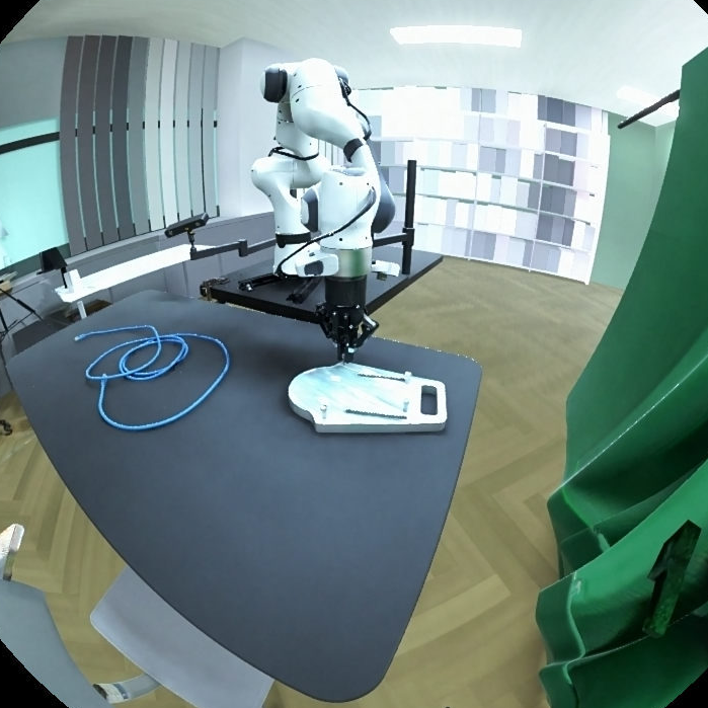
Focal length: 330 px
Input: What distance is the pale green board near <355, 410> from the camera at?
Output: 53.1 cm
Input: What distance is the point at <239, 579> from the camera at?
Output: 29.1 cm
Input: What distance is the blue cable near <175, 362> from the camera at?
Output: 65.9 cm
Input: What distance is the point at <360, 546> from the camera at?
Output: 33.9 cm
